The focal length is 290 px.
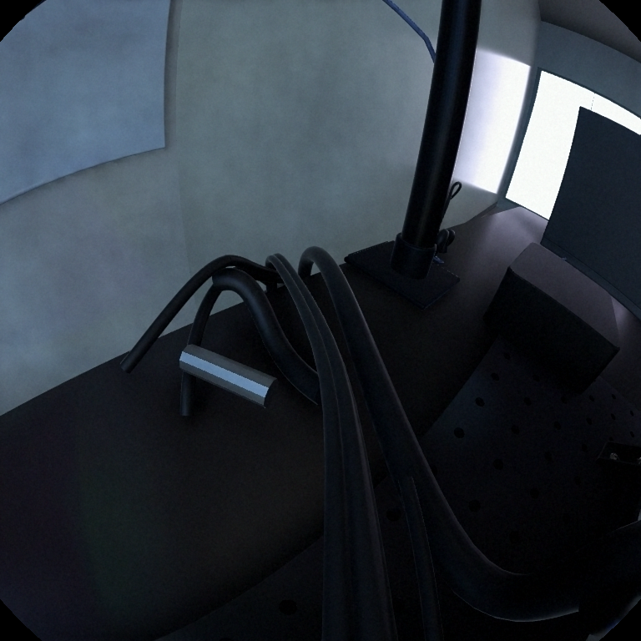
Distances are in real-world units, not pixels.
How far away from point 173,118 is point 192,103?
46mm

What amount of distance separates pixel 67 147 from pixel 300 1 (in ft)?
1.89

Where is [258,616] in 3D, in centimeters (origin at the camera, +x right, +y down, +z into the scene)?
(-1.9, 9.3, 5.6)

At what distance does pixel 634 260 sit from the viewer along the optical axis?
10.05 inches

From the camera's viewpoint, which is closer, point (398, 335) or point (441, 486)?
point (441, 486)

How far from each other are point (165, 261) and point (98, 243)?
0.16 m

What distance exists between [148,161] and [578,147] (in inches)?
27.98

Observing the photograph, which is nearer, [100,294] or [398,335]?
[398,335]

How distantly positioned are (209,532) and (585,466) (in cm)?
18.9

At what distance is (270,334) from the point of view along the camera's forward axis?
0.15m

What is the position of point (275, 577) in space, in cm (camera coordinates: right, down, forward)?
(-1.4, 8.3, 6.8)

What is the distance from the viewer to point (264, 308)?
0.15m

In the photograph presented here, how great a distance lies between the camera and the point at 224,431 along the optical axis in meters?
0.12

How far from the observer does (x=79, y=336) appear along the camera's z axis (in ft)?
1.50

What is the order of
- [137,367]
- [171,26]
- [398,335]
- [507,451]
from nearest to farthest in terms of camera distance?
[507,451], [137,367], [398,335], [171,26]

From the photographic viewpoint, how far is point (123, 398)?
0.12 metres

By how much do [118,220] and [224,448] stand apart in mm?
509

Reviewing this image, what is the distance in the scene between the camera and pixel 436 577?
69mm

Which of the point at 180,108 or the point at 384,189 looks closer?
the point at 180,108

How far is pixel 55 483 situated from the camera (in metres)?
0.08

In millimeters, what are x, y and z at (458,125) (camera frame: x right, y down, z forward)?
(94, -132, 152)

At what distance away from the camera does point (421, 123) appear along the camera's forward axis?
1.02 metres

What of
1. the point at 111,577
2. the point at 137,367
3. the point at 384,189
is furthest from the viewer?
the point at 384,189
